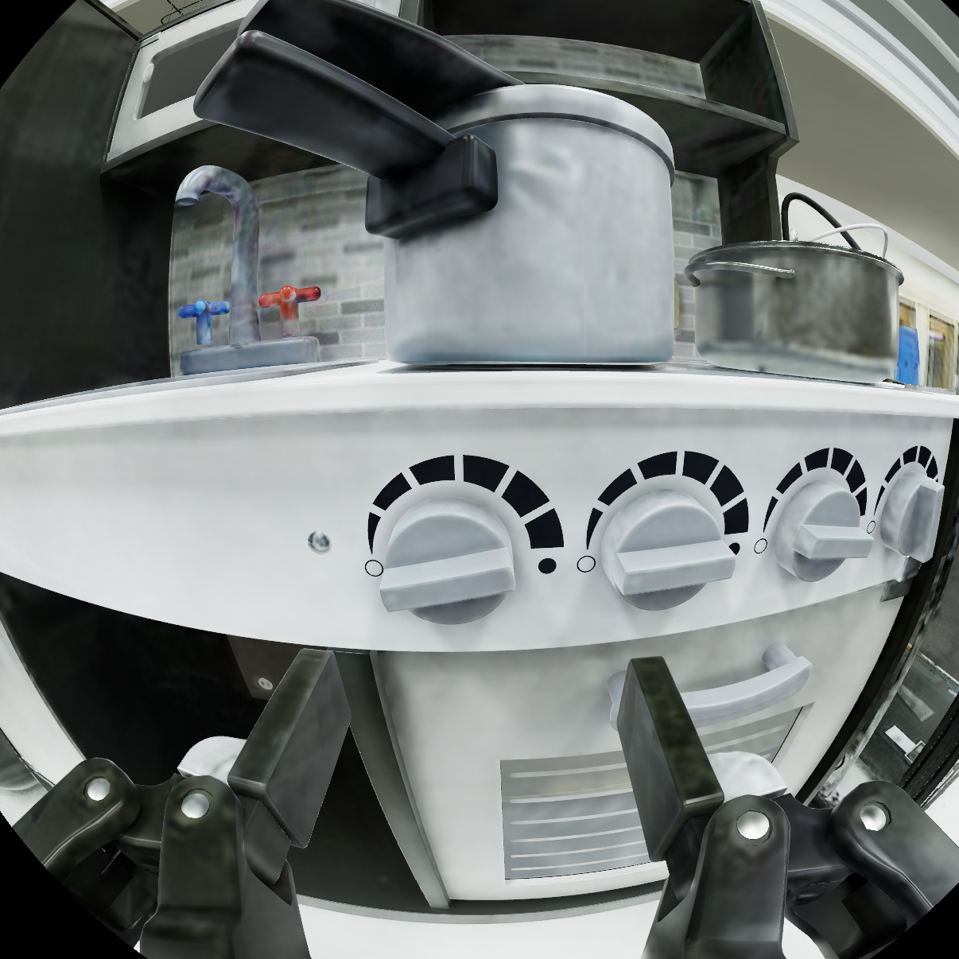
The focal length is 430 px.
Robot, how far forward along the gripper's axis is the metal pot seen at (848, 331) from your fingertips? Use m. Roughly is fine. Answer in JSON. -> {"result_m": 0.07}
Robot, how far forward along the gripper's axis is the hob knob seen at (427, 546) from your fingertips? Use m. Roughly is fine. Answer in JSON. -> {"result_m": 0.04}
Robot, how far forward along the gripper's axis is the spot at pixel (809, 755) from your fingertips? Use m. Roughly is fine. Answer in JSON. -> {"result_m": 0.07}
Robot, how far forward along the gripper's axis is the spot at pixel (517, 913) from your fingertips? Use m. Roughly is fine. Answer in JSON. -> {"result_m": 0.05}
